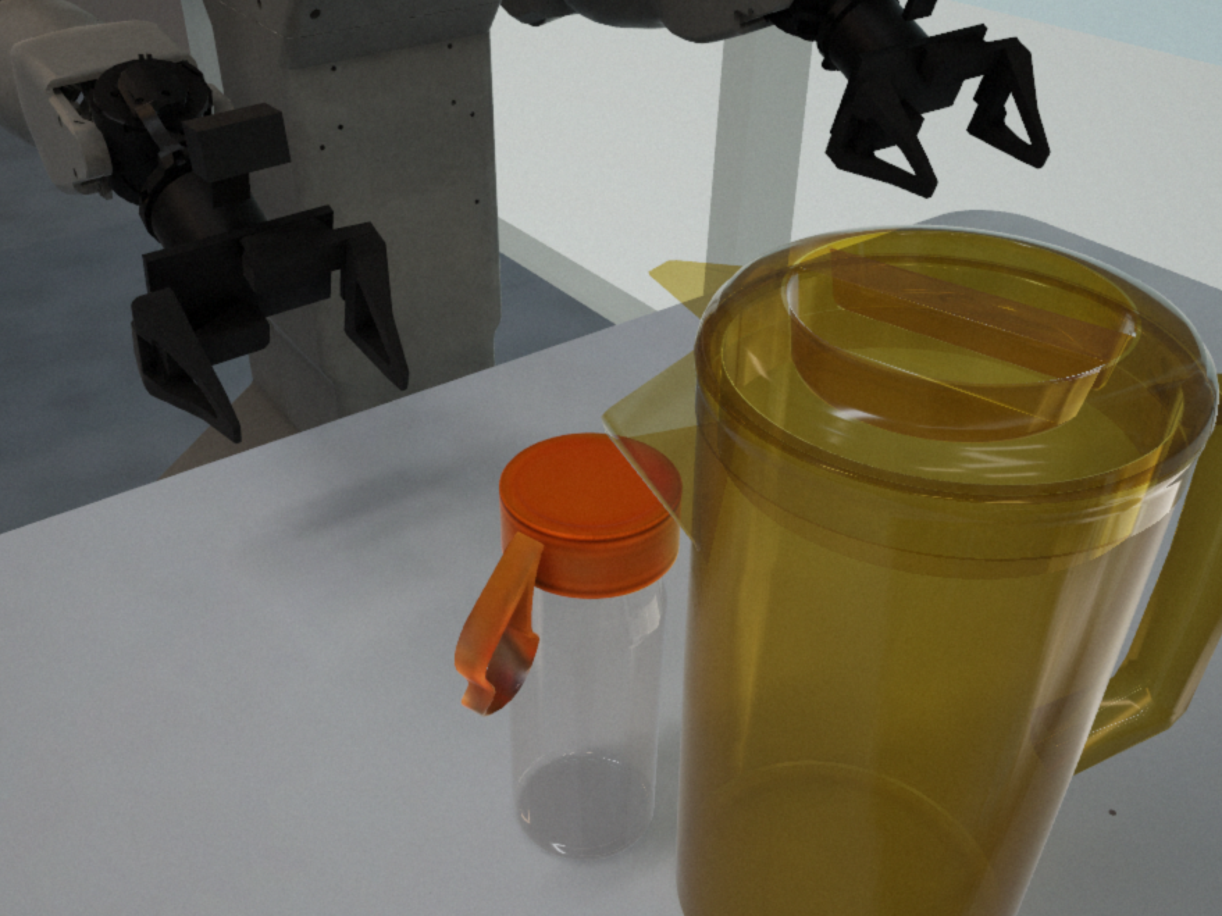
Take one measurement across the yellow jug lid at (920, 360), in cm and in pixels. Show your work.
Real size ≈ 14.3 cm
Edges: (695, 340), (1219, 387)
Size in the image = √((1219 - 695)² + (387 - 340)²) = 526 px
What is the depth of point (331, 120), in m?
0.935
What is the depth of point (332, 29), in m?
0.877
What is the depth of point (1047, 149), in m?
0.791
